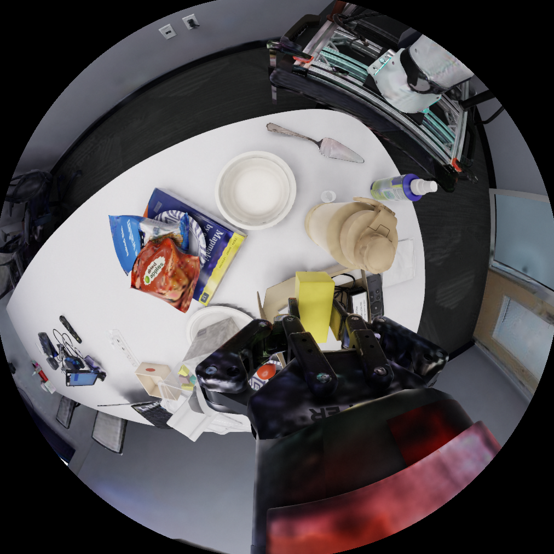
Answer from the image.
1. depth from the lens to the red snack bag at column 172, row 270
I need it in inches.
12.4 in
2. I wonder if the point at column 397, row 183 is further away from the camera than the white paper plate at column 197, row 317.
nope
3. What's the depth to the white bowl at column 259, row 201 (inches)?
15.7 in
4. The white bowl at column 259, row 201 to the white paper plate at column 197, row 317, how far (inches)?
12.9 in
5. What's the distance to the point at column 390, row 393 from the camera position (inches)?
2.4 in
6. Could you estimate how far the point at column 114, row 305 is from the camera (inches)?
19.3 in
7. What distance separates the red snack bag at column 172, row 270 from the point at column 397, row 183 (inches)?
17.1 in
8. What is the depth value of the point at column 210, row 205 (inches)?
15.7 in
